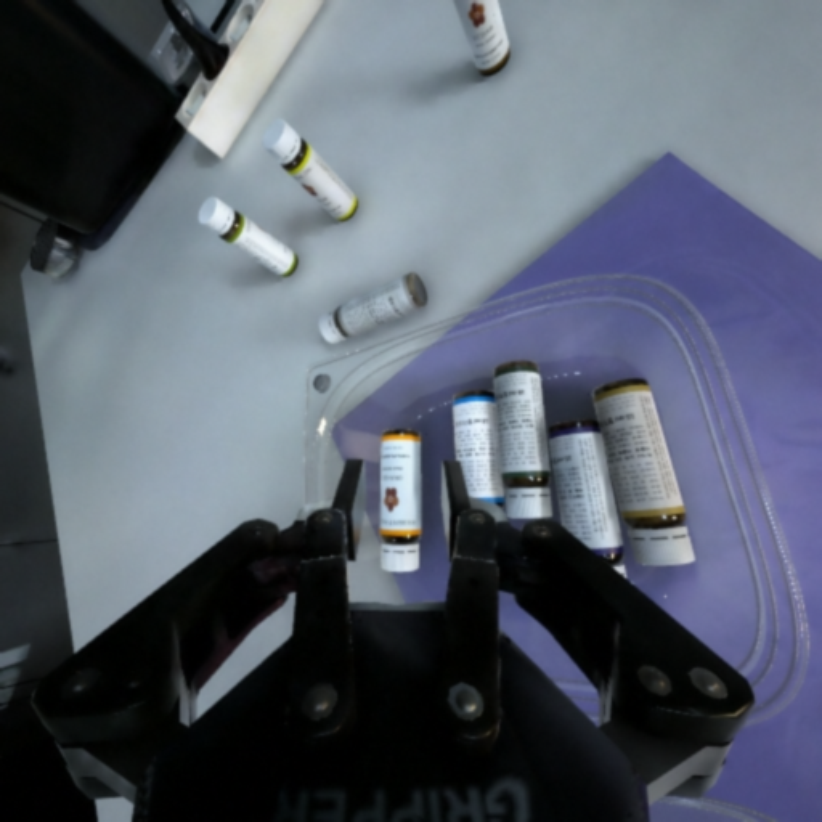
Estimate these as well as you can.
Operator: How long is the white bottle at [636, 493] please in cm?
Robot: 6.3 cm.
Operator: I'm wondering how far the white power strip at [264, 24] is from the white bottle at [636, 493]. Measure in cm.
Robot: 51.7 cm.
